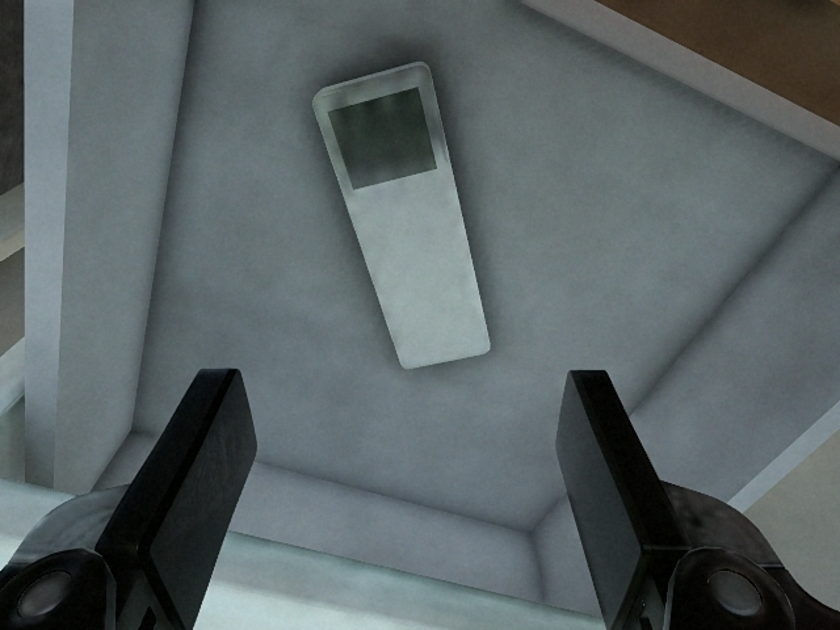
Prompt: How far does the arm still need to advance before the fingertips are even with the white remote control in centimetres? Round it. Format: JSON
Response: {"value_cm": 10}

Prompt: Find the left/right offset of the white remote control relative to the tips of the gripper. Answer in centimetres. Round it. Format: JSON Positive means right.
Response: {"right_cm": -1}

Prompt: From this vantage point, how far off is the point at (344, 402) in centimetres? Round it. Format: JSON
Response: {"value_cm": 27}

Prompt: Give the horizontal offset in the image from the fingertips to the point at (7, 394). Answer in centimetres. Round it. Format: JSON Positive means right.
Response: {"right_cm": -14}

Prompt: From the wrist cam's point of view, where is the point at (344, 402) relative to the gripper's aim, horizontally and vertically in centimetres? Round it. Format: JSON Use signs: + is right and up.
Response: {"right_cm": -4, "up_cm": -11}

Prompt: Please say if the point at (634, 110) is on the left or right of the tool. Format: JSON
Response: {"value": "right"}

